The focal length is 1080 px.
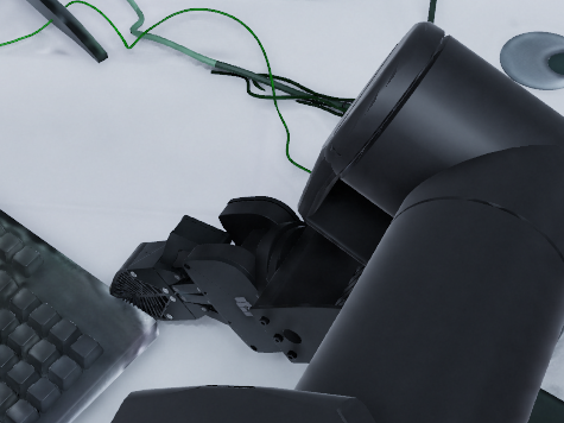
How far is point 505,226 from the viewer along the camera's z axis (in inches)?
15.68

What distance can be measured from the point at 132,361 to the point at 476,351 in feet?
1.278

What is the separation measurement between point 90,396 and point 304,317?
0.680 feet

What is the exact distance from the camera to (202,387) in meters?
0.310

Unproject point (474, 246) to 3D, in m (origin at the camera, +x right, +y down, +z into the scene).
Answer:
(0.067, 0.012, 0.388)

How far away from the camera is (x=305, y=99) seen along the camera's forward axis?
0.861 metres

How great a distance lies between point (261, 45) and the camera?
882 mm

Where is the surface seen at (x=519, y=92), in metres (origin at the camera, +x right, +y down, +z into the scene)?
(0.094, -0.048, 0.446)

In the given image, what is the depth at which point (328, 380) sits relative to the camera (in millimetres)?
349

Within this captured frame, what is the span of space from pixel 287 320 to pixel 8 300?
0.838 feet

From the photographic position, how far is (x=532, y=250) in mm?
397

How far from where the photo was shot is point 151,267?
0.663m

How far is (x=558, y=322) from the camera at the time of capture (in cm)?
40.0

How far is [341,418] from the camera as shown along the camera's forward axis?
0.277 metres

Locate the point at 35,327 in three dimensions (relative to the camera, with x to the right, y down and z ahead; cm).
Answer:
(-16.3, 7.7, 70.4)

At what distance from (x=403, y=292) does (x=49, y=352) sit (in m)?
0.372
